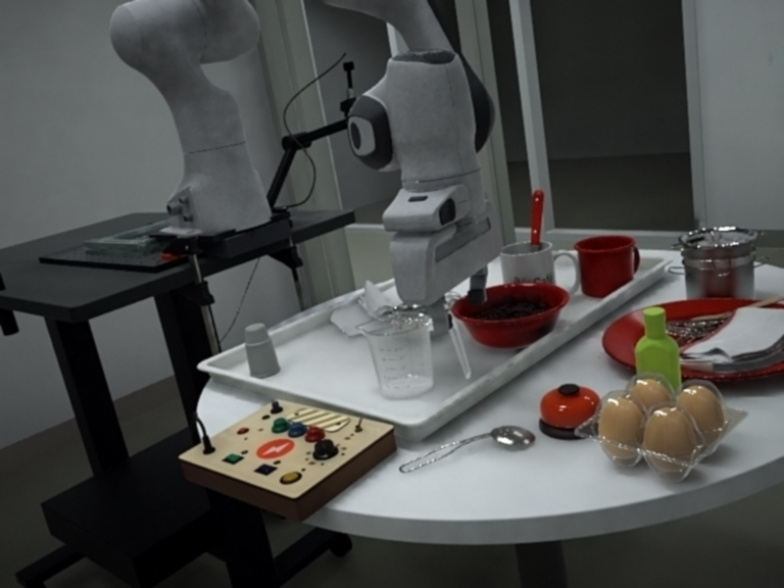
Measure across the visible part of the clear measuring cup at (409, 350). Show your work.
True size: about 7.6 cm
Opposite edges: (373, 365), (430, 343)
Size in the image = sqrt((430 - 373)^2 + (365 - 343)^2) = 61 px
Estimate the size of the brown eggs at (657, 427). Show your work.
True size: about 10.4 cm
Opposite edges: (625, 466), (697, 379)
Size in the image = sqrt((697 - 625)^2 + (466 - 379)^2) = 113 px
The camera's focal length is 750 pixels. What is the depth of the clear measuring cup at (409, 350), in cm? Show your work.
Distance = focal length * true size / size in the image = 750 * 7.6 / 61 = 93.4 cm
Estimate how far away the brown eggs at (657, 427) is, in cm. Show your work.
Distance = focal length * true size / size in the image = 750 * 10.4 / 113 = 69.0 cm
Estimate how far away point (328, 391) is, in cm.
98.3
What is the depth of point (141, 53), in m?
1.156
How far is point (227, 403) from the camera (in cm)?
102.0
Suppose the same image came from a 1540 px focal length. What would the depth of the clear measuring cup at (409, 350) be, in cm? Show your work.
Distance = focal length * true size / size in the image = 1540 * 7.6 / 61 = 191.9 cm
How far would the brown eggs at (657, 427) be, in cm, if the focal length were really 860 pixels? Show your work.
Distance = focal length * true size / size in the image = 860 * 10.4 / 113 = 79.2 cm
